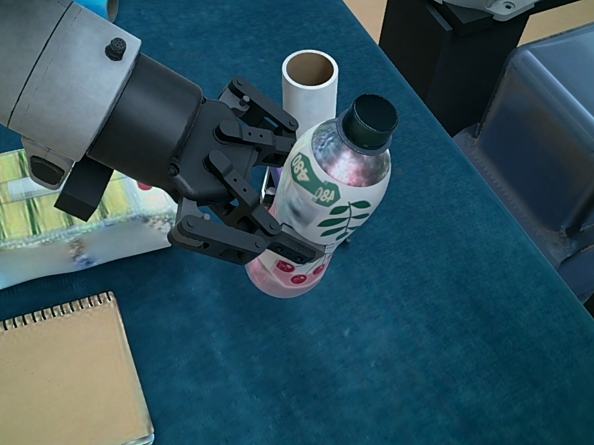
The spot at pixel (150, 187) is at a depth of sixty-two centimetres.
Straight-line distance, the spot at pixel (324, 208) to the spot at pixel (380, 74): forty-four centimetres.
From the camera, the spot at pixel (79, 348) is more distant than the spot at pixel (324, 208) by seventeen centimetres.
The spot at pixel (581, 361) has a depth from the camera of sixty-two centimetres.
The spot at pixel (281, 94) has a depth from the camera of seventy-nine centimetres.
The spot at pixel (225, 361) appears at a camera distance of sixty centimetres.
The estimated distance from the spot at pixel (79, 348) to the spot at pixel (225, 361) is thirteen centimetres.
